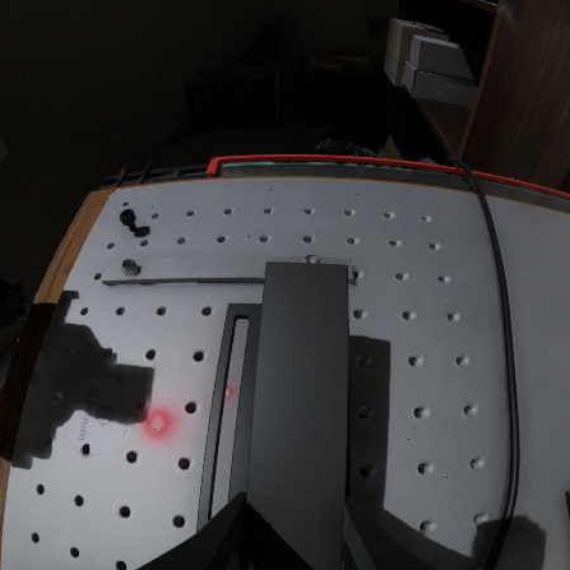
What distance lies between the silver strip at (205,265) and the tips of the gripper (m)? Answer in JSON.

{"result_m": 0.129}

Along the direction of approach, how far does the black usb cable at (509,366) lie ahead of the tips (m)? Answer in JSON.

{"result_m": 0.055}

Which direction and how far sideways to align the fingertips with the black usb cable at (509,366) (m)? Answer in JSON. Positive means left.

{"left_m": -0.104}

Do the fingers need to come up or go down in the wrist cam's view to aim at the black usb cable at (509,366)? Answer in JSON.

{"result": "up"}

